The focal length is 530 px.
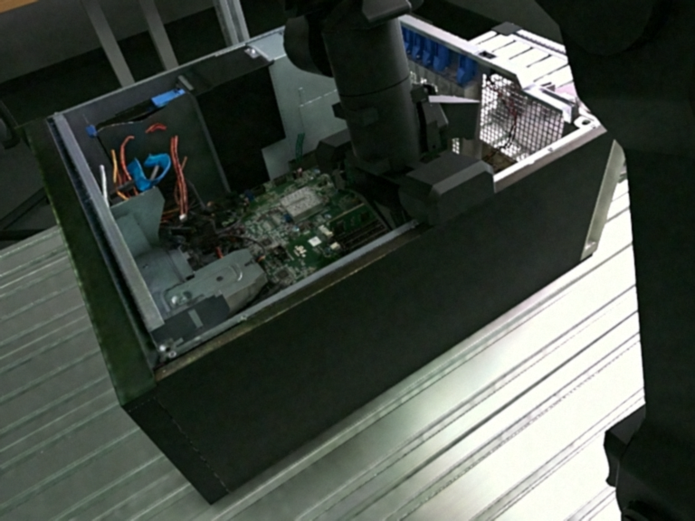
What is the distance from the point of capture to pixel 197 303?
0.376 metres

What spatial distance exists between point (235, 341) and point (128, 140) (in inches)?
13.69

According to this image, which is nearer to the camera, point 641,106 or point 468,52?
point 641,106

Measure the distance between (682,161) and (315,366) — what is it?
0.936 feet

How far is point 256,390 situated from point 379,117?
8.66 inches

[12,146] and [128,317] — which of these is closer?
[128,317]

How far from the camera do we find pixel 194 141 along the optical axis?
62.3 centimetres

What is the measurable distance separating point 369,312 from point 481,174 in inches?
5.12

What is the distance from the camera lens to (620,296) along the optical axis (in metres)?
0.542

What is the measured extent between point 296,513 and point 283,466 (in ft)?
0.135

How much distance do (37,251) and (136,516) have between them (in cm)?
41.4

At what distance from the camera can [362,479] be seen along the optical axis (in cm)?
45.0

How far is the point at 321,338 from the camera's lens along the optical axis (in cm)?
38.7

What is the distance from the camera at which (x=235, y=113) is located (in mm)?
619

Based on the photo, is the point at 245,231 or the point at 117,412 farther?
the point at 245,231

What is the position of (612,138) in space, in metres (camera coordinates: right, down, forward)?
(0.223, -0.103, 0.445)

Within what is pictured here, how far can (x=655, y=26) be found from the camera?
0.503 feet

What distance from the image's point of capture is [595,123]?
44.6 centimetres

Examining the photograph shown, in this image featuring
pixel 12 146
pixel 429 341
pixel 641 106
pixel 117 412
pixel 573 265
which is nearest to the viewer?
pixel 641 106

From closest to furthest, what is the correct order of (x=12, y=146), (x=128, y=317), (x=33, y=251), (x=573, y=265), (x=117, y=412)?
1. (x=128, y=317)
2. (x=117, y=412)
3. (x=573, y=265)
4. (x=33, y=251)
5. (x=12, y=146)

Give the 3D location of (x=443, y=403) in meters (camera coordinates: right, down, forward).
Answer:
(0.087, 0.129, 0.474)

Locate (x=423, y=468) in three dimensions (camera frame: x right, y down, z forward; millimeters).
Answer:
(63, 173, 437)

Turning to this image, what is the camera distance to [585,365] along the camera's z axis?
0.482 meters
